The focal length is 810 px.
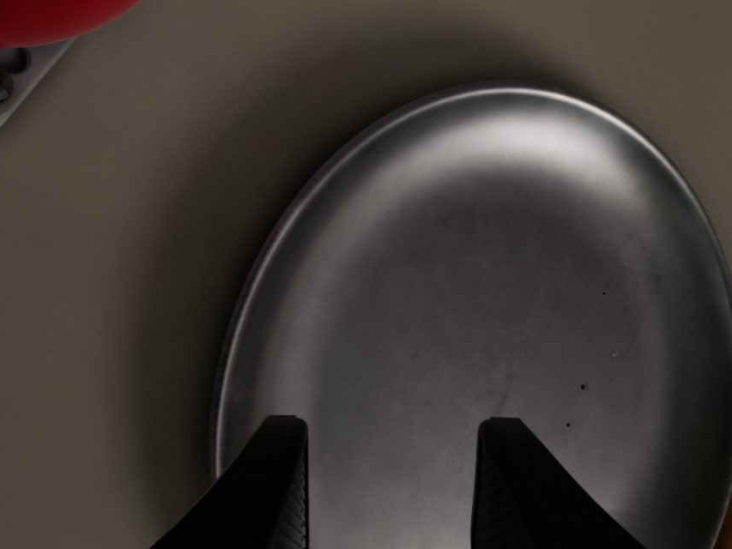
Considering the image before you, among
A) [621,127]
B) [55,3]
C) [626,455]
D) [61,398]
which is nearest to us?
[55,3]

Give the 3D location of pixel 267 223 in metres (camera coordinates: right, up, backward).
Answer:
(-0.026, 0.014, -0.218)

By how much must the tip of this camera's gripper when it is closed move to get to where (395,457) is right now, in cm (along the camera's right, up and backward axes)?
(0.5, -2.5, -11.8)

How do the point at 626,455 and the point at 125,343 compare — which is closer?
the point at 125,343

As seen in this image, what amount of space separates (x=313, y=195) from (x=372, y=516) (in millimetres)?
97

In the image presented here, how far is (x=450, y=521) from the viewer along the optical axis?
0.250 meters

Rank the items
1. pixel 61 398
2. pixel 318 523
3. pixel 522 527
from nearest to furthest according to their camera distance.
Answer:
pixel 522 527, pixel 61 398, pixel 318 523

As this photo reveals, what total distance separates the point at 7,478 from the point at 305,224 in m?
0.093

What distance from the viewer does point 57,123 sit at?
0.625 feet

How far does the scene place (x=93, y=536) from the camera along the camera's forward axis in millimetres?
198

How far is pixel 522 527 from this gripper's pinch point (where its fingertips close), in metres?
0.033

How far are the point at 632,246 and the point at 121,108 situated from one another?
0.177 m

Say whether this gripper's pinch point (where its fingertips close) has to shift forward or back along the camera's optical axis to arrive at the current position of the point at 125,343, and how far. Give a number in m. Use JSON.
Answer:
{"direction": "forward", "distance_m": 0.079}

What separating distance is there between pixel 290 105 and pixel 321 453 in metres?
0.097

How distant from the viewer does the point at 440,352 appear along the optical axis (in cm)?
24.6

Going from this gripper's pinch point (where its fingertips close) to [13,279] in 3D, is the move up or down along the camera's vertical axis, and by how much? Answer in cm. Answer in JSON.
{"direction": "up", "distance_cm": 2.8}

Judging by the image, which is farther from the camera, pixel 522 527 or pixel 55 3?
pixel 55 3

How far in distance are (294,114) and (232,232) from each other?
1.46 inches

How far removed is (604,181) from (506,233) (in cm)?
4.2

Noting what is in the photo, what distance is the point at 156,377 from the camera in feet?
0.670

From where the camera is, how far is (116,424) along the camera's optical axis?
0.655 feet

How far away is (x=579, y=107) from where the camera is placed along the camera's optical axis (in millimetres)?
250

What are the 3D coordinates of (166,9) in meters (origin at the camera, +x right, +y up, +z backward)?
(-0.050, 0.066, -0.202)

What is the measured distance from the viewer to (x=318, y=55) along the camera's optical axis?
223 mm

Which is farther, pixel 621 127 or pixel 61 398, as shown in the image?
pixel 621 127

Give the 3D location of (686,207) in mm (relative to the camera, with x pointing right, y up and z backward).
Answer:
(109, 23, -278)

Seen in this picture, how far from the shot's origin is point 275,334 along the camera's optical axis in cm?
21.4
